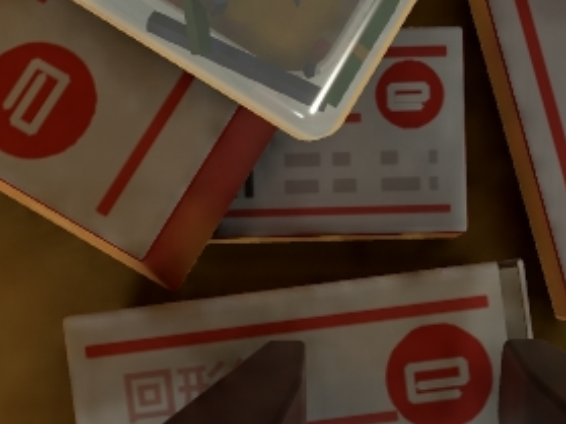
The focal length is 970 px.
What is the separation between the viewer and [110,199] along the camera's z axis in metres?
0.110

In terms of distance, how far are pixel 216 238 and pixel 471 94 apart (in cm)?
4.3

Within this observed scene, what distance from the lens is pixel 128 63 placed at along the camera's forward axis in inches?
4.46

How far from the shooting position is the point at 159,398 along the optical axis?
4.43 inches

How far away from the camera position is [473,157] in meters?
0.142

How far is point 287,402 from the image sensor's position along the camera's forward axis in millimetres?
85

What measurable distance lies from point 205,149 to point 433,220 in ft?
0.118

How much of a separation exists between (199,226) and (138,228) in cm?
1.4

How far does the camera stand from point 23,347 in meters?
0.143

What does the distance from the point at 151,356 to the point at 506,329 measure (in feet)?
0.137

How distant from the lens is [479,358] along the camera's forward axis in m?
0.111

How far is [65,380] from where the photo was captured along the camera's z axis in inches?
5.60

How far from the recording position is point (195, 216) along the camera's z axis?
0.117 meters

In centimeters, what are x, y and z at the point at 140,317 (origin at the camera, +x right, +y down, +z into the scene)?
(-1.7, 1.2, 11.4)

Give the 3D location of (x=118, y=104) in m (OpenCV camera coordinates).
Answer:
(-0.018, -0.012, 0.112)

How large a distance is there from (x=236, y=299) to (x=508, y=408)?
0.034 m

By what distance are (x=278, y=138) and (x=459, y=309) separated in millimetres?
37

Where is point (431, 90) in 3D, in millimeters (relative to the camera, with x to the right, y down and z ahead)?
(20, -16, 132)
